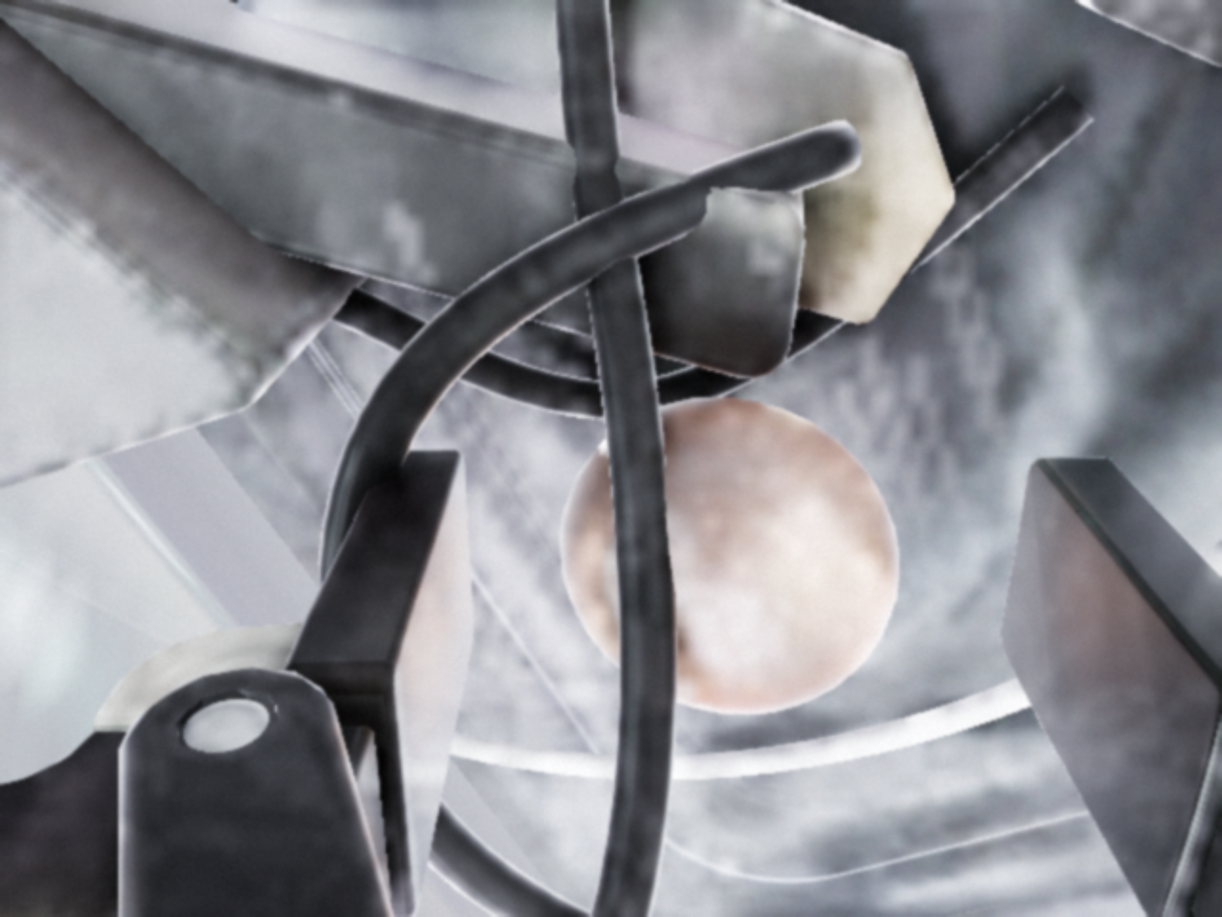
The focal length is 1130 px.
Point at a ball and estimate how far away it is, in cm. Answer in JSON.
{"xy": [770, 516], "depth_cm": 9.8}
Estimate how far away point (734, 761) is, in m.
0.15
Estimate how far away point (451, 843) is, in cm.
11.2
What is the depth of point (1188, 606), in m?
0.08
